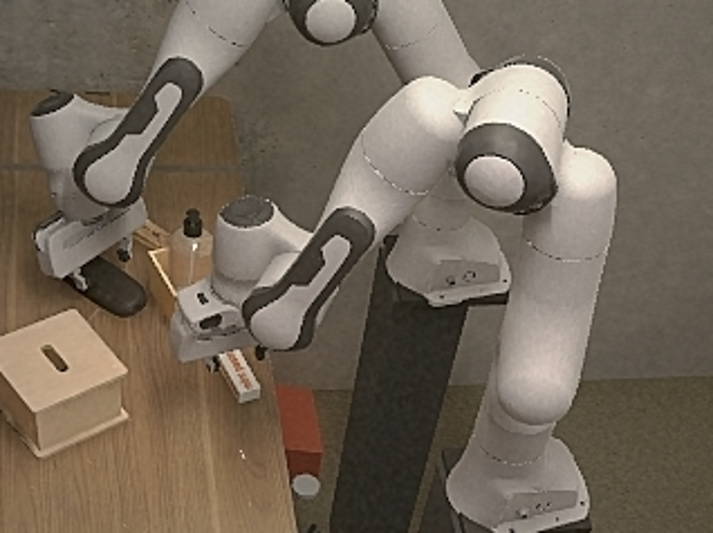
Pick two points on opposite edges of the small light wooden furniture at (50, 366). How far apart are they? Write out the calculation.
True size ~ 18.5 cm
Opposite edges: (31, 324), (84, 441)
Size in the image = sqrt((84 - 31)**2 + (441 - 324)**2) = 128 px
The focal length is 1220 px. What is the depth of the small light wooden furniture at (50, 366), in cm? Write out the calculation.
Distance = focal length * true size / size in the image = 1220 * 18.5 / 128 = 176.3 cm
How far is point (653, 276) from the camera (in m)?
3.093
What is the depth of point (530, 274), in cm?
149.7
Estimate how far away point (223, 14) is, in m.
1.658
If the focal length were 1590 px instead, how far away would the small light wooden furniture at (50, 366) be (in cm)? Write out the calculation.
Distance = focal length * true size / size in the image = 1590 * 18.5 / 128 = 229.8 cm
